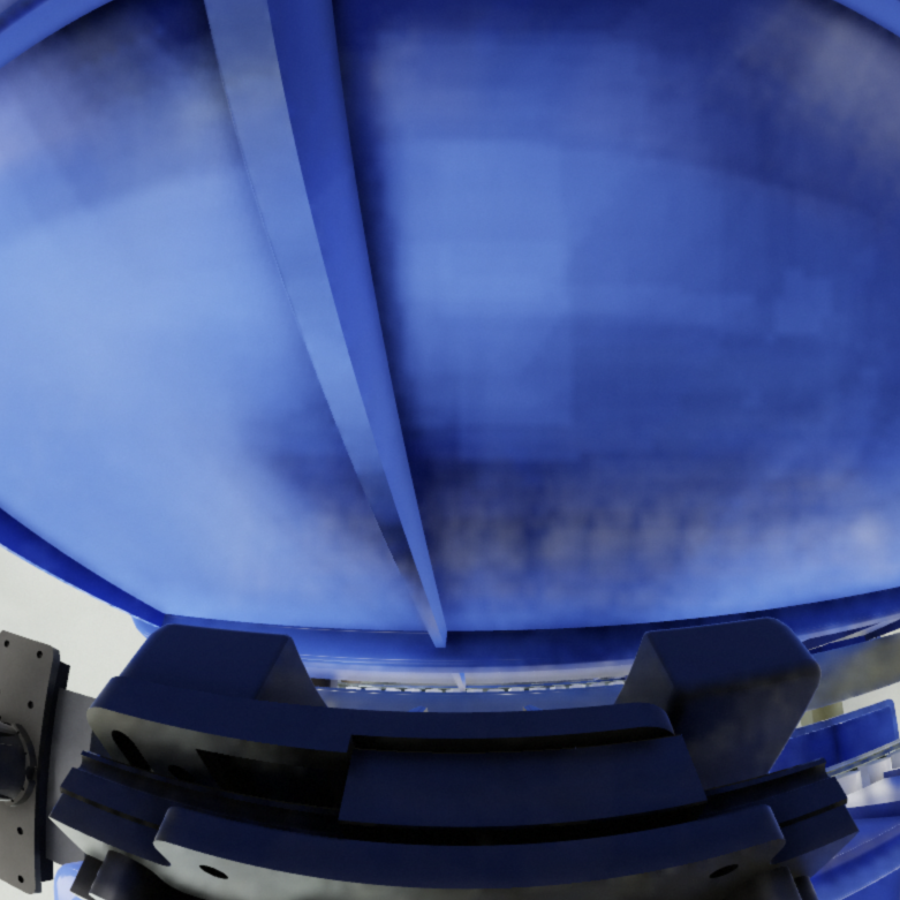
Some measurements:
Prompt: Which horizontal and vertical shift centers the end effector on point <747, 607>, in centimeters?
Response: 9.6cm right, then 3.1cm up

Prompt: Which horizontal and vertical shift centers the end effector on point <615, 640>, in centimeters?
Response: 4.8cm right, then 2.1cm up

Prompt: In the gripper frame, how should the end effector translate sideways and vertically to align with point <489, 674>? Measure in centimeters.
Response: 0.8cm right, then 6.5cm down

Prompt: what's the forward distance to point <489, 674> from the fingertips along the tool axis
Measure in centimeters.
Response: 8.6cm

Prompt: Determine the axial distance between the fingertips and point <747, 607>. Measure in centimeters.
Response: 1.2cm

